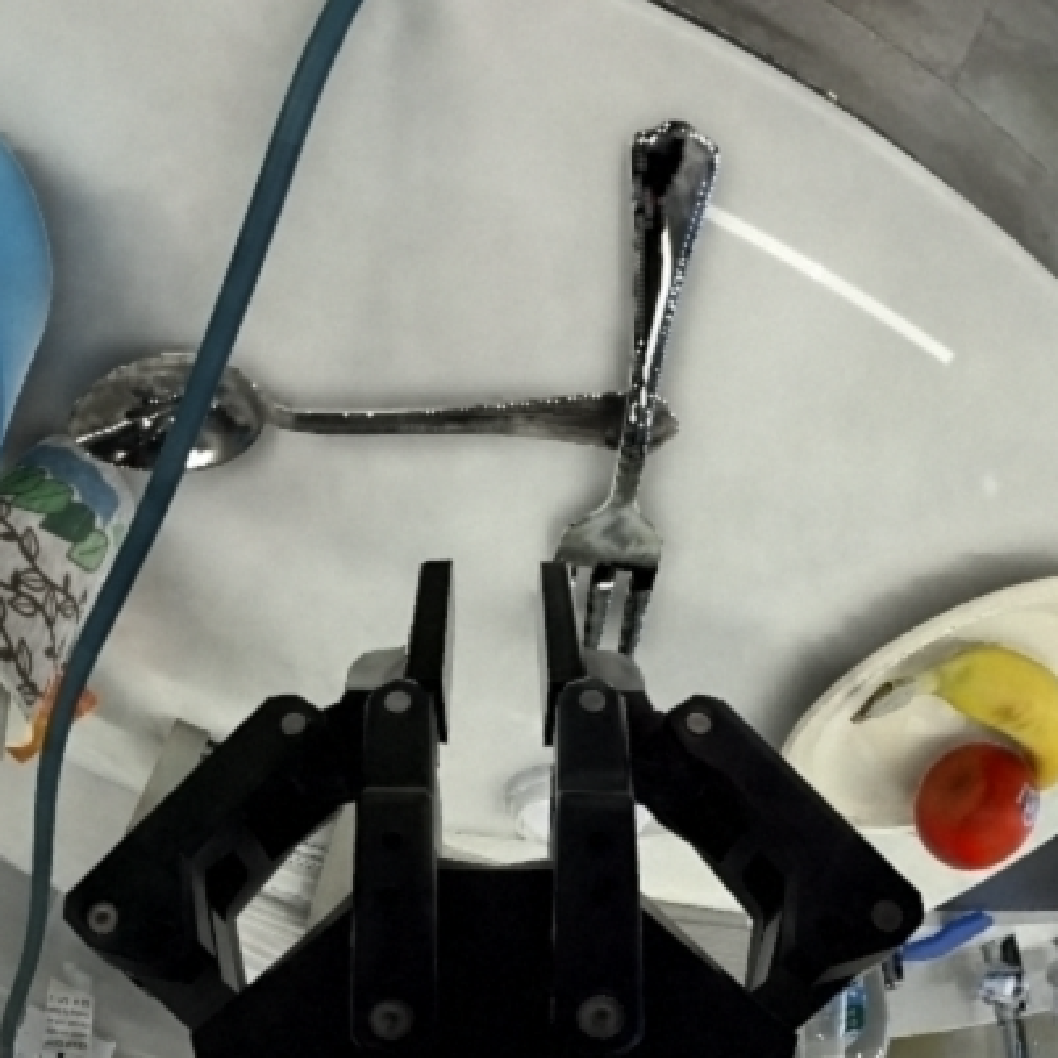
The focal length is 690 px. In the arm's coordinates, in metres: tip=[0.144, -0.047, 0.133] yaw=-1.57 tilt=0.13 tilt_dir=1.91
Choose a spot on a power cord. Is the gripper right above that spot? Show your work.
Power cord: pixel (227, 314)
Spot straight below the gripper: (520, 411)
Offset right in the image ~ -0.068 m
Offset up in the image ~ 0.056 m
Image right, in the arm's axes = (cos(yaw), sin(yaw)) = (cos(-1.57), sin(-1.57)) = (0.001, -1.000)
Image up, in the arm's axes = (-sin(yaw), cos(yaw)) = (1.000, 0.001)
Move = offset right * image right + offset up * image up = -0.068 * (0.001, -1.000) + 0.056 * (1.000, 0.001) = (0.056, 0.068) m
Target = tip + move = (0.144, -0.047) + (0.056, 0.068) = (0.200, 0.021) m
Length of the move = sqrt(0.056**2 + 0.068**2) = 0.088 m
Lined up (within 0.02 m)? 0.088 >= 0.02, so no
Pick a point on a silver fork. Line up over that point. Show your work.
Silver fork: pixel (690, 169)
Spot straight below the gripper: (520, 411)
Offset right in the image ~ 0.047 m
Offset up in the image ~ 0.084 m
Image right, in the arm's axes = (cos(yaw), sin(yaw)) = (cos(-1.57), sin(-1.57)) = (0.001, -1.000)
Image up, in the arm's axes = (-sin(yaw), cos(yaw)) = (1.000, 0.001)
Move = offset right * image right + offset up * image up = 0.047 * (0.001, -1.000) + 0.084 * (1.000, 0.001) = (0.084, -0.047) m
Target = tip + move = (0.144, -0.047) + (0.084, -0.047) = (0.228, -0.094) m
Length of the move = sqrt(0.084**2 + (-0.047)**2) = 0.096 m
Already lined up (within 0.02 m)? 0.096 >= 0.02, so no
